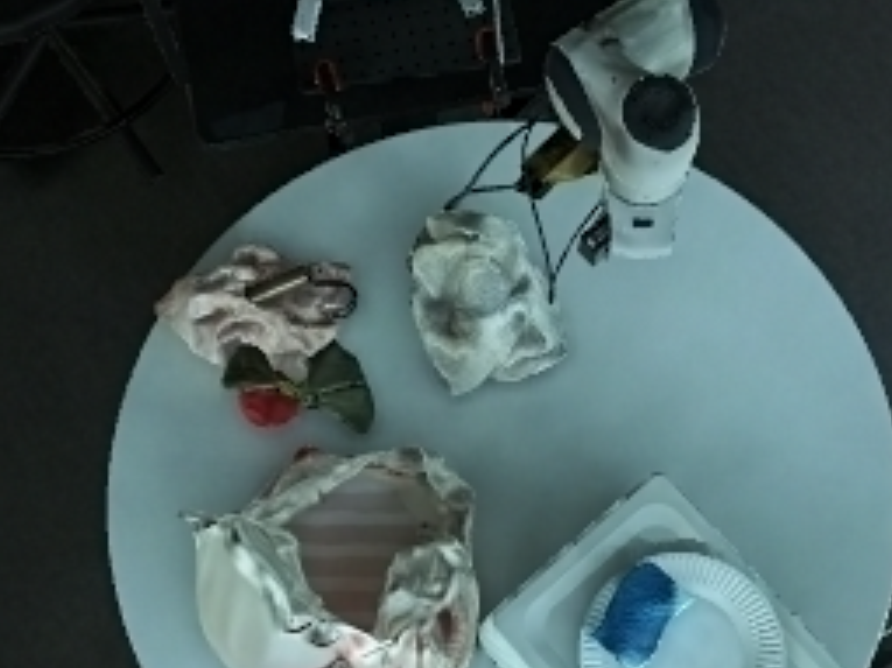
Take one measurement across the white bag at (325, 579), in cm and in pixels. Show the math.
Actual size ≈ 32.4 cm
Endpoints: (196, 588), (472, 569)
Apparent size = √((472 - 196)² + (588 - 569)²) = 277 px
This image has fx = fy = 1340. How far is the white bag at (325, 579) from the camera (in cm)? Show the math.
Distance = focal length × actual size / apparent size = 1340 × 32.4 / 277 = 156.7 cm
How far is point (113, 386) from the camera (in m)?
2.518
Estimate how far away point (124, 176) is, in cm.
261.4
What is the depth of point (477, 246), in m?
1.629
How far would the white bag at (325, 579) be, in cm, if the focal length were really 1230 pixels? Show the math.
Distance = focal length × actual size / apparent size = 1230 × 32.4 / 277 = 143.9 cm
